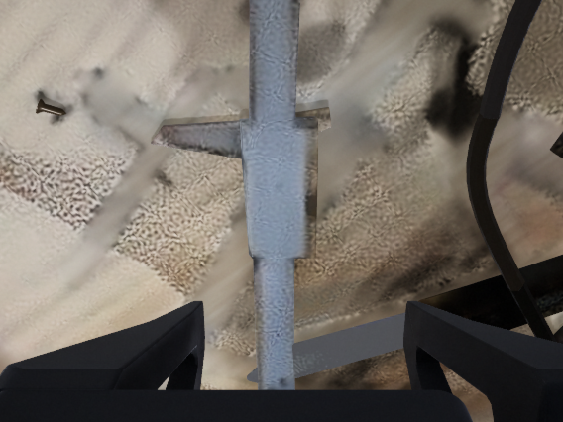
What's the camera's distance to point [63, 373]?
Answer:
3 inches.
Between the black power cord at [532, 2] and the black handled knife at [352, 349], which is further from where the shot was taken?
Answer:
The black handled knife.
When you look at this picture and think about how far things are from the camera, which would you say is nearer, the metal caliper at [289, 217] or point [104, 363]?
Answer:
Point [104, 363].
